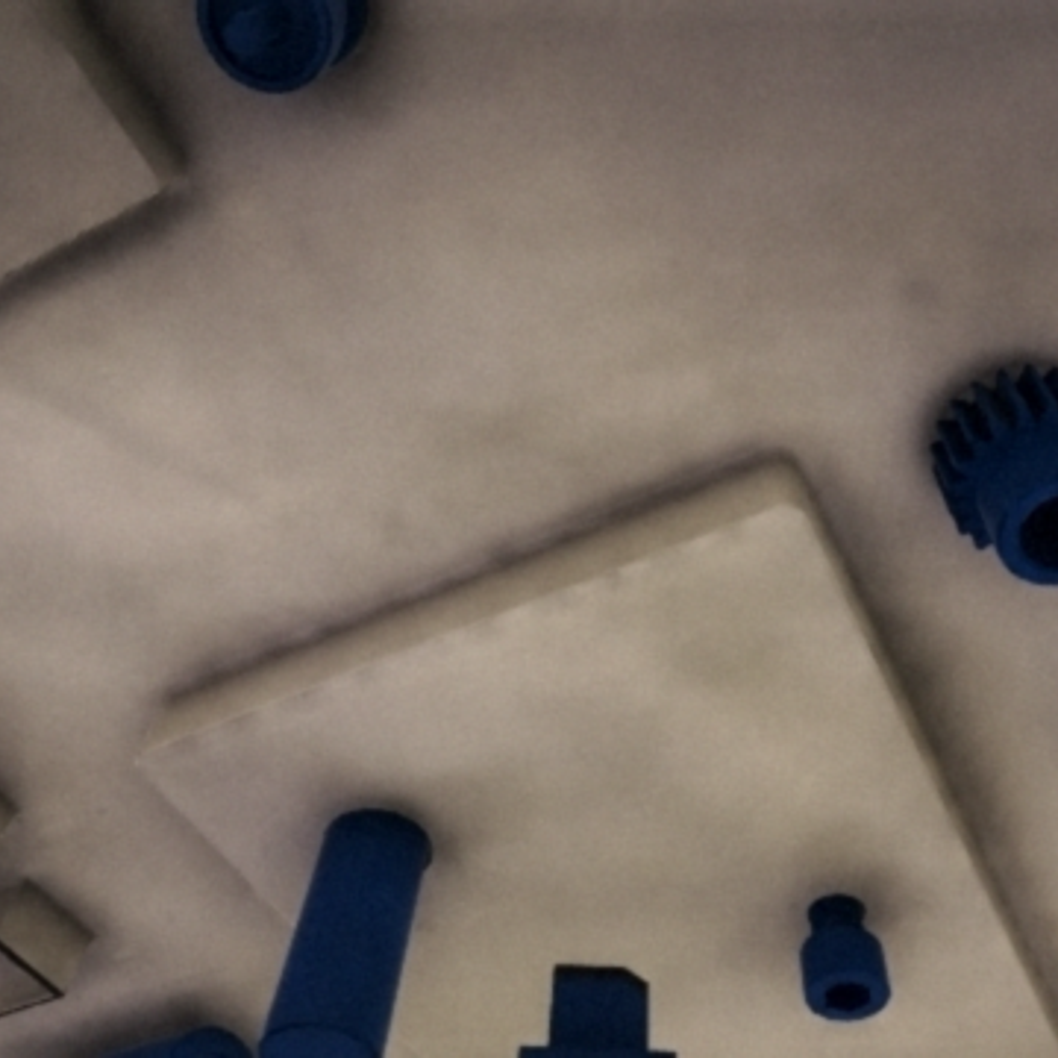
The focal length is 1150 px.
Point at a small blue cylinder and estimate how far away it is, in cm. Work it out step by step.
Location: (839, 985)
Opposite edges: (799, 966), (884, 949)
Apparent size = sqrt((884 - 799)^2 + (966 - 949)^2) = 87 px
Physical size: about 1.3 cm
Distance from the camera = focal length * physical size / apparent size = 1150 * 1.3 / 87 = 17.2 cm
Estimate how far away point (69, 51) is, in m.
0.119
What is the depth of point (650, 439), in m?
0.151
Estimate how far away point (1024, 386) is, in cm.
14.2
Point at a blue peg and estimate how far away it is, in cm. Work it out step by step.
Location: (336, 921)
Opposite edges: (297, 927), (405, 950)
Apparent size = sqrt((405 - 297)^2 + (950 - 927)^2) = 110 px
Physical size: about 1.5 cm
Distance from the camera = focal length * physical size / apparent size = 1150 * 1.5 / 110 = 15.7 cm
